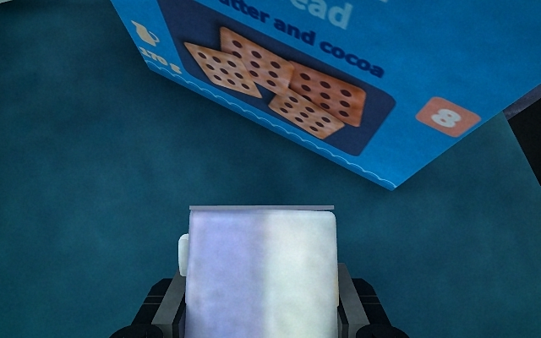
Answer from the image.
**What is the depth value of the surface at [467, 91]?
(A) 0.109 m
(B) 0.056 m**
A

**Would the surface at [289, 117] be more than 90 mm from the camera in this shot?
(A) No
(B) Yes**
B

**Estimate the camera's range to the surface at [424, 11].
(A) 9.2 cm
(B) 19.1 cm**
A

